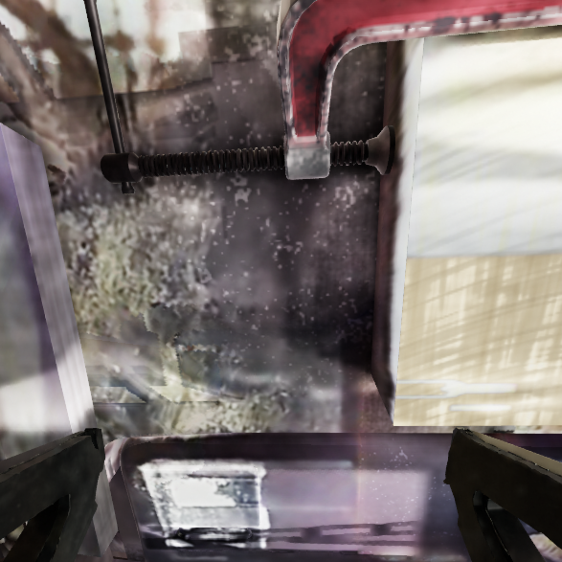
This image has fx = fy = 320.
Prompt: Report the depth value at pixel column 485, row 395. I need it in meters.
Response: 0.128 metres

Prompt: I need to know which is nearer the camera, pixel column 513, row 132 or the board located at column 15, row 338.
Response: pixel column 513, row 132

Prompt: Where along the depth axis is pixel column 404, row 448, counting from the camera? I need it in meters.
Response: 0.189 metres

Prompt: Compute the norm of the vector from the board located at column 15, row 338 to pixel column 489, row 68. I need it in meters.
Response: 0.219 metres

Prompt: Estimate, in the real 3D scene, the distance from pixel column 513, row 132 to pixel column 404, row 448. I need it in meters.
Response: 0.171 metres

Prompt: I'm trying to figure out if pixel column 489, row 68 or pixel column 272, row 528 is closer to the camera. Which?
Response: pixel column 489, row 68

